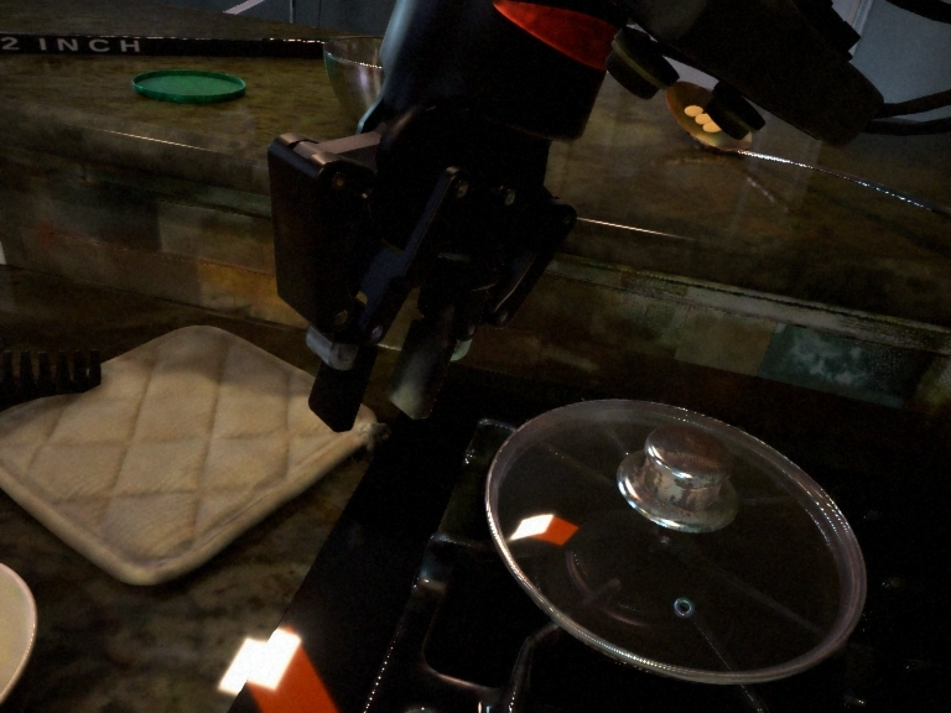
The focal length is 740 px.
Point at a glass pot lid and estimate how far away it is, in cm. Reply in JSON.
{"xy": [658, 576], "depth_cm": 33.2}
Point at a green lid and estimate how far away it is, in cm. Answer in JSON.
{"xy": [216, 88], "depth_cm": 60.9}
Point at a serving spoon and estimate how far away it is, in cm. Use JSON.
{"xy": [691, 95], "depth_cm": 66.3}
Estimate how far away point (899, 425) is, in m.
0.550
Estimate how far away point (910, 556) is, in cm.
47.4
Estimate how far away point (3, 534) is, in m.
0.418
